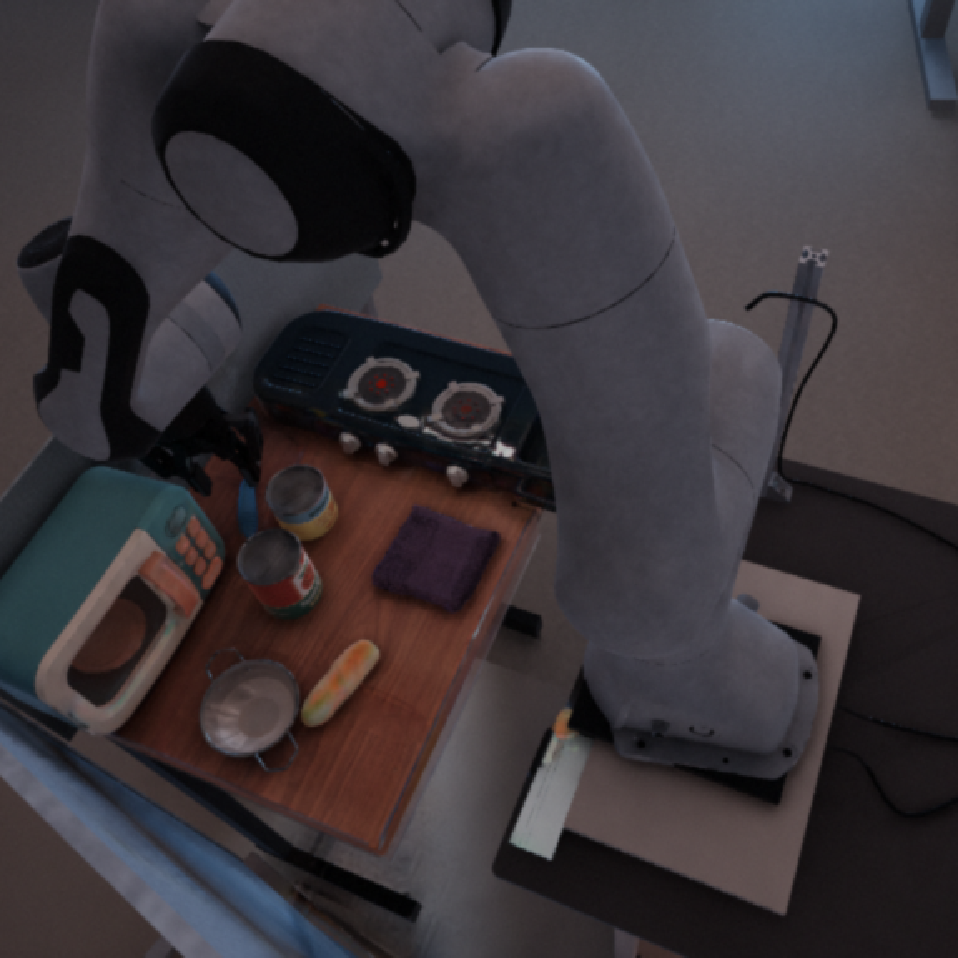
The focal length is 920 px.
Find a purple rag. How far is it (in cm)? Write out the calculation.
Location: (449, 579)
Edge pixels: (392, 543), (482, 575)
Size in the image = √((482 - 392)² + (575 - 543)²) = 96 px
Actual size ≈ 10.7 cm
Depth = focal length × actual size / size in the image = 920 × 10.7 / 96 = 102.5 cm
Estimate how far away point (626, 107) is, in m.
2.61
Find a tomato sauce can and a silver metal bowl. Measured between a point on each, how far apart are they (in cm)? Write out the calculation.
Tomato sauce can: at (273, 564), depth ≈ 92.9 cm
Silver metal bowl: at (248, 727), depth ≈ 91.1 cm
Gap in the image plane ≈ 16.1 cm
Depth gap = 92.9 - 91.1 = 1.8 cm
Straight-line distance = √(gap in the image plane² + depth gap²) = √(16.1² + 1.8²) = 16.2 cm
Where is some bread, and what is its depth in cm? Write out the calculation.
Location: (335, 697)
Edge pixels: (305, 724), (371, 642)
Size in the image = √((371 - 305)² + (724 - 642)²) = 105 px
Actual size ≈ 10.0 cm
Depth = focal length × actual size / size in the image = 920 × 10.0 / 105 = 87.6 cm
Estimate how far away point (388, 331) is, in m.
1.14
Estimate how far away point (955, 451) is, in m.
1.89
